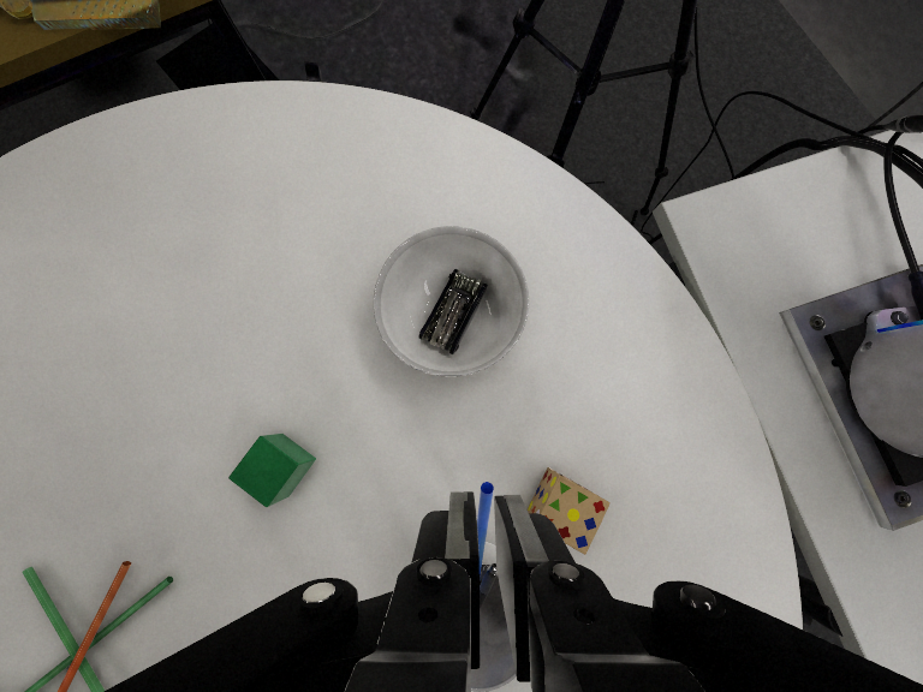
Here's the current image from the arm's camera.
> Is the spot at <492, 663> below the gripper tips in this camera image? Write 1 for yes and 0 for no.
1.
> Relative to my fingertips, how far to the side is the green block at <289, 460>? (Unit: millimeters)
About 176 mm to the left.
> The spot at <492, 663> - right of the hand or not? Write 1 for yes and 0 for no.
1
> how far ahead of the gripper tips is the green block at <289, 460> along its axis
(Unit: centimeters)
27 cm from the fingertips.
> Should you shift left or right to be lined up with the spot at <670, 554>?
Right, I think.
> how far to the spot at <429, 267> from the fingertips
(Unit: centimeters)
35 cm in a straight line.
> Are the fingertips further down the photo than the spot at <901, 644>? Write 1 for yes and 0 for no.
0.
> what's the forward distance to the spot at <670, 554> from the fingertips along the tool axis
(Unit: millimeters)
About 299 mm along the axis.
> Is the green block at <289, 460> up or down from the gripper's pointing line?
The gripper should go down.
